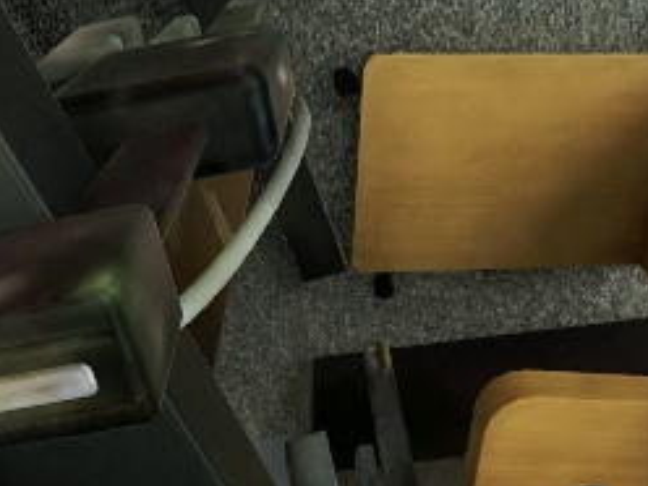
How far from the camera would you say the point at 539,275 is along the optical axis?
1.019 metres

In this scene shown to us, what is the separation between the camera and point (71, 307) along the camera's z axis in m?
0.070

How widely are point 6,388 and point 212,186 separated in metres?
0.352

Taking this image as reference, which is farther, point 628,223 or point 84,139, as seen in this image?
point 628,223

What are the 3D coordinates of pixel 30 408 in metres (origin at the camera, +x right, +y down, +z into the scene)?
(-0.032, 0.019, 0.075)

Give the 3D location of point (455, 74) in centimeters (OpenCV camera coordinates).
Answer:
(17.0, -21.2, 84.6)

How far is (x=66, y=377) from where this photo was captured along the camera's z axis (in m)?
0.072

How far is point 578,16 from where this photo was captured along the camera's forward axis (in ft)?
2.788

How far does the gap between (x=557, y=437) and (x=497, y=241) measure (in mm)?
694

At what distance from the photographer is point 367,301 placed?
1.039 m

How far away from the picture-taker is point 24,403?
0.074 m

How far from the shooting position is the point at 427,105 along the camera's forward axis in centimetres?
86.3

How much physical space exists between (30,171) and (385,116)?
30.90 inches

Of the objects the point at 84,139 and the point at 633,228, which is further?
the point at 633,228

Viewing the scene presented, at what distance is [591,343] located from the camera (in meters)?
1.011

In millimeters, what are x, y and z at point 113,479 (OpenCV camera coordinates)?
(-43, 49, 138)

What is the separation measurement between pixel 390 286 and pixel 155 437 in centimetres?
87.5

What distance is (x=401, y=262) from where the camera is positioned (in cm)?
96.5

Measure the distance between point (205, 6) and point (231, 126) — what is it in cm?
67.8

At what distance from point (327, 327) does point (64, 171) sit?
95.4 cm
